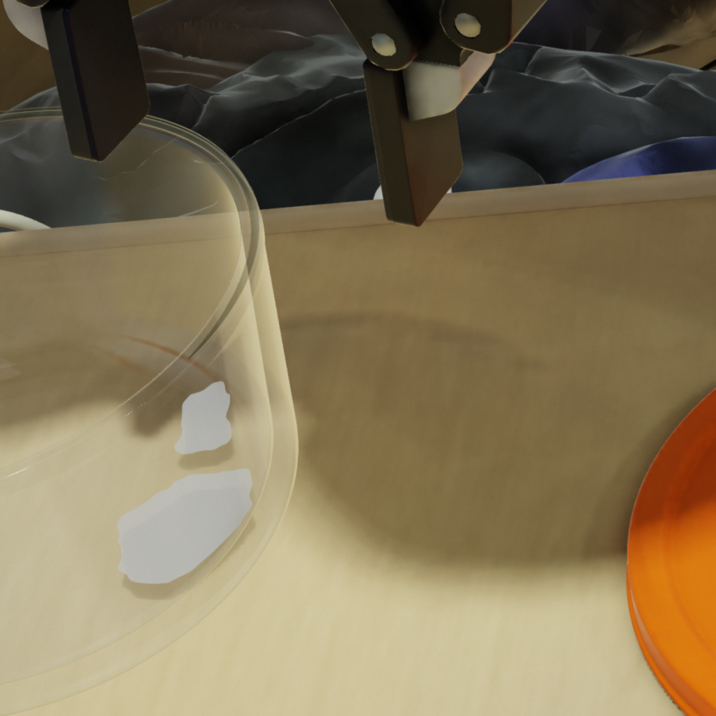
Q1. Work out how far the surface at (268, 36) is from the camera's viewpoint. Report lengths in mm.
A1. Approximately 1245 mm.

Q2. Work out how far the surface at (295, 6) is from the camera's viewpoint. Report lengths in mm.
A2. Approximately 1271 mm.

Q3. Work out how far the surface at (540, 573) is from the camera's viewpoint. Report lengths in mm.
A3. Approximately 587 mm.

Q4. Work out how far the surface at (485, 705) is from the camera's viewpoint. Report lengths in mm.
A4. Approximately 559 mm.

